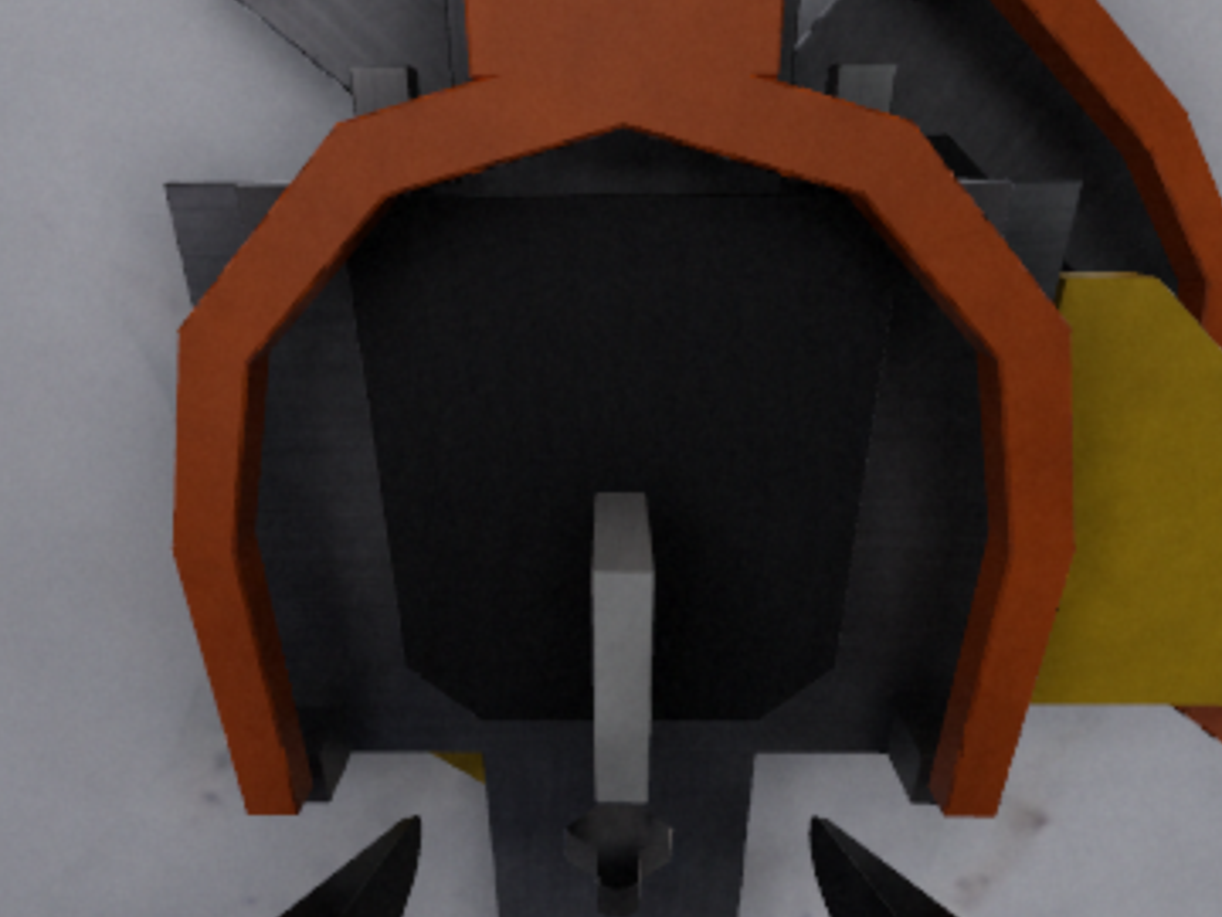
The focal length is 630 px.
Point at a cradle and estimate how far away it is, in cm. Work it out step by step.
Pixel: (683, 466)
Edge pixels: (204, 663), (940, 156)
Span in the image = sqrt((940 - 204)^2 + (663 - 156)^2) = 894 px
True span: about 8.0 cm
Distance from the camera = focal length * true span / span in the image = 630 * 8.0 / 894 = 5.6 cm
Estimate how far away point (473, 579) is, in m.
0.066
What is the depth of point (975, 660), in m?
0.064
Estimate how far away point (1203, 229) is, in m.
0.077
